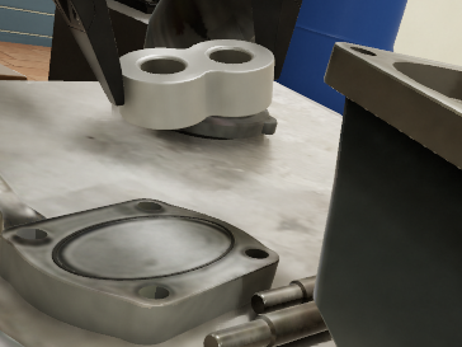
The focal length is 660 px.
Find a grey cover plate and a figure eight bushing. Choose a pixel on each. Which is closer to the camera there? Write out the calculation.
Grey cover plate: at (65, 272), depth ≈ 23.5 cm
Figure eight bushing: at (155, 75), depth ≈ 28.2 cm
Depths: 23.5 < 28.2
Answer: grey cover plate
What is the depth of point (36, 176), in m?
0.33
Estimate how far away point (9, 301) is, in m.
0.24
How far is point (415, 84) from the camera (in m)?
0.17
